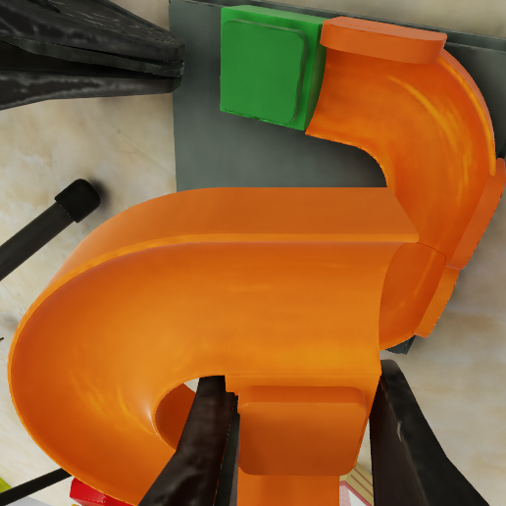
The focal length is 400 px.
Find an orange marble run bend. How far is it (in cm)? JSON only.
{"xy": [380, 91], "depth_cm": 12.8}
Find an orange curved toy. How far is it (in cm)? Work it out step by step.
Pixel: (264, 301)
Edge pixels: (45, 286), (379, 379)
Size in pixels = √((379 − 45)² + (379 − 286)²) = 347 px
True size ≈ 6.4 cm
Depth = focal length × true size ÷ size in pixels = 400 × 6.4 ÷ 347 = 7.4 cm
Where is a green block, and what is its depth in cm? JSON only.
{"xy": [284, 70], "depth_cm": 12.1}
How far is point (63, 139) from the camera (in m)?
0.22
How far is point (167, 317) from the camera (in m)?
0.08
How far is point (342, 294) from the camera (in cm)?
8.1
